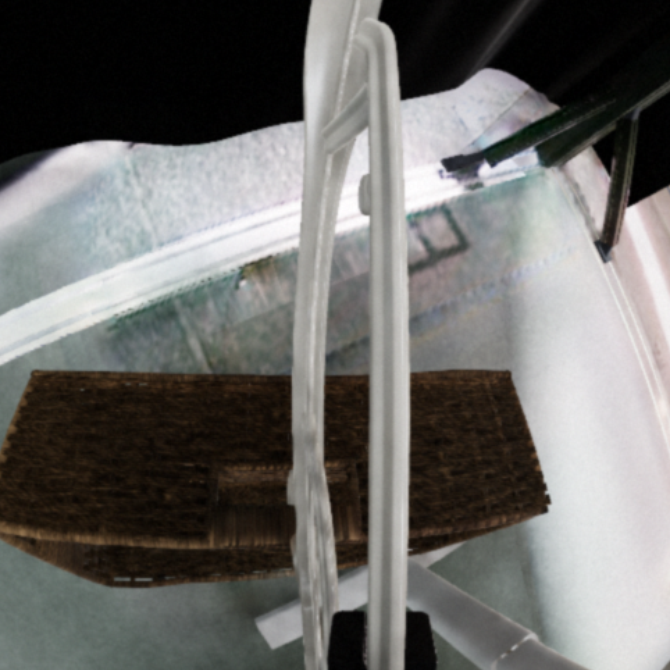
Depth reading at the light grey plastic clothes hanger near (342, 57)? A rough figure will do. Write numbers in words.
thirteen centimetres
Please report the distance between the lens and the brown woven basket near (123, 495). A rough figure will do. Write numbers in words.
twenty-two centimetres
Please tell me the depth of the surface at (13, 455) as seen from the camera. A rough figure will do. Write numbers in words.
twenty-two centimetres
